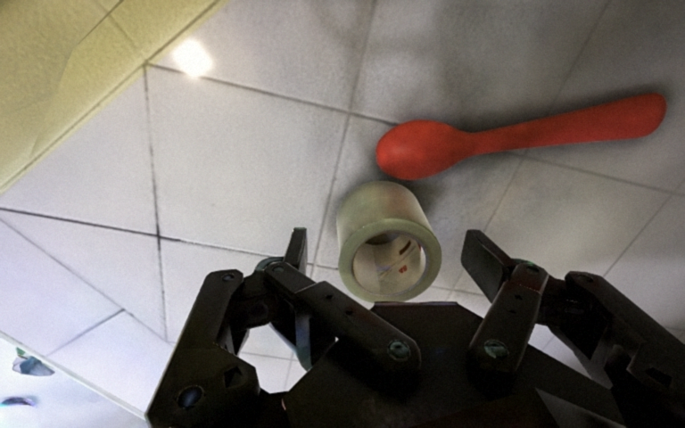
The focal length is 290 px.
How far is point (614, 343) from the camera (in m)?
0.10
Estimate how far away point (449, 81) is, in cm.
15.5
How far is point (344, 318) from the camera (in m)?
0.09
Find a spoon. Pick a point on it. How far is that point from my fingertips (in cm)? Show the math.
Where the fingertips would meet: pixel (382, 233), depth ≈ 17.6 cm
Spoon: pixel (442, 144), depth ≈ 16.0 cm
Forward = object depth − fingertip depth = 16.0 − 17.6 = -1.6 cm
Right of the fingertips ≈ 3.1 cm
Down from the fingertips ≈ -5.0 cm
Straight-line distance = √(forward² + right² + down²) = √((-1.6)² + 3.1² + (-5.0)²) = 6.1 cm
